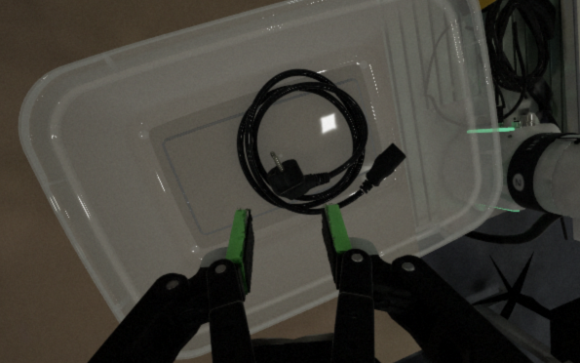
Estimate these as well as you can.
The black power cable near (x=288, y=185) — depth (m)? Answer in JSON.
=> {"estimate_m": 0.288}
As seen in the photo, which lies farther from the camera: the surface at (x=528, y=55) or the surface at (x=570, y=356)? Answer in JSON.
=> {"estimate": "surface at (x=570, y=356)"}
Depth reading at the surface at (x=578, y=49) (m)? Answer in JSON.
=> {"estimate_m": 0.508}
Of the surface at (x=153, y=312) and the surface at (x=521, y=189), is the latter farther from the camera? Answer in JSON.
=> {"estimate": true}
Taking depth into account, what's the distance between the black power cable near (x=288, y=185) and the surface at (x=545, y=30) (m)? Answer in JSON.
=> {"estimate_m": 0.607}
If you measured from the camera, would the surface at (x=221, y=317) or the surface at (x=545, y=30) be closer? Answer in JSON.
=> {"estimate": "surface at (x=221, y=317)"}
